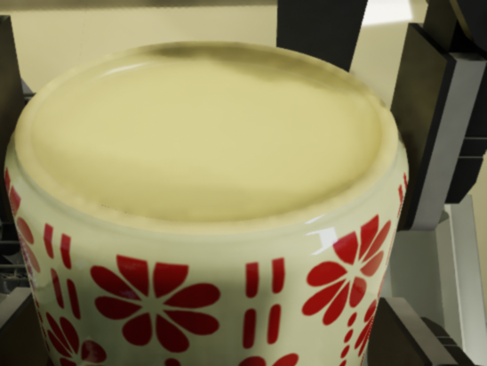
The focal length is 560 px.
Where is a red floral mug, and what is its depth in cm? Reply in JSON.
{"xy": [171, 272], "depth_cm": 8.3}
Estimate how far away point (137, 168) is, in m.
0.100
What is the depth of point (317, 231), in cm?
8.6
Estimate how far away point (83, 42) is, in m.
1.375
